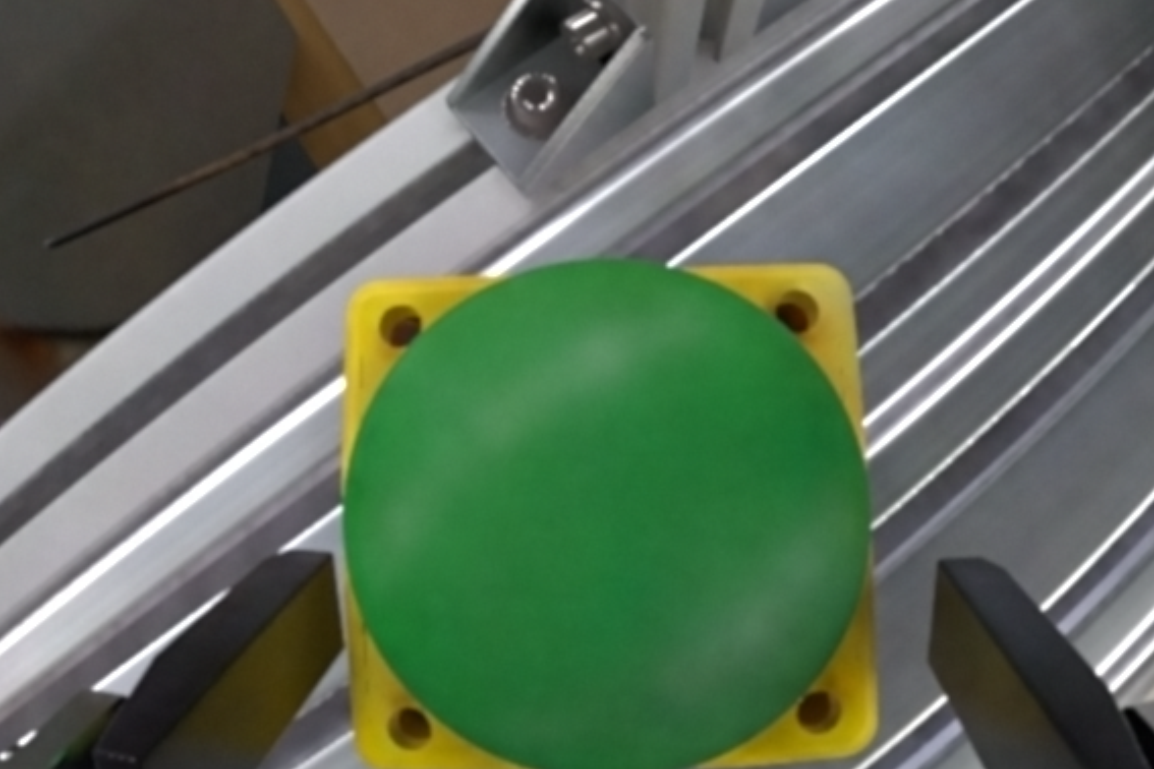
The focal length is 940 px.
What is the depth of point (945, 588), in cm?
11.4
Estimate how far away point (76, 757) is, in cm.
6.7
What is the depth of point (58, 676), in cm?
18.0
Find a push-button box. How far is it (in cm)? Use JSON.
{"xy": [631, 487], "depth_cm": 9.4}
